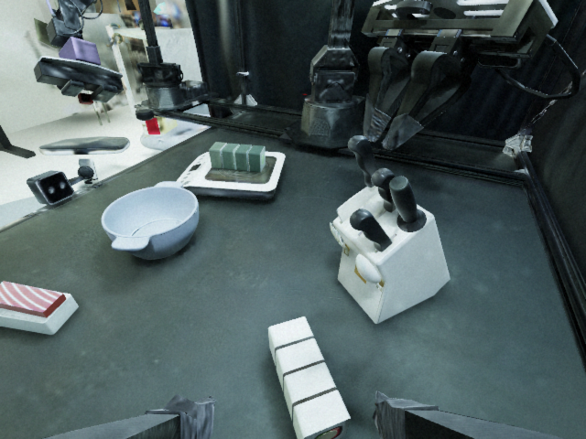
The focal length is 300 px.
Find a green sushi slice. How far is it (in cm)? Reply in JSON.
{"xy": [230, 157], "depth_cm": 51.6}
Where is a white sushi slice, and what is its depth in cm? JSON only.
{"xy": [306, 385], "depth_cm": 23.3}
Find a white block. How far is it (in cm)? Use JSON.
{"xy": [276, 335], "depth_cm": 26.7}
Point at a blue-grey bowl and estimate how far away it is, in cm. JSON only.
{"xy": [145, 224], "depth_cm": 44.2}
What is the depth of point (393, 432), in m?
0.10
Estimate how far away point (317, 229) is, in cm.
45.4
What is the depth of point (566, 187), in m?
0.46
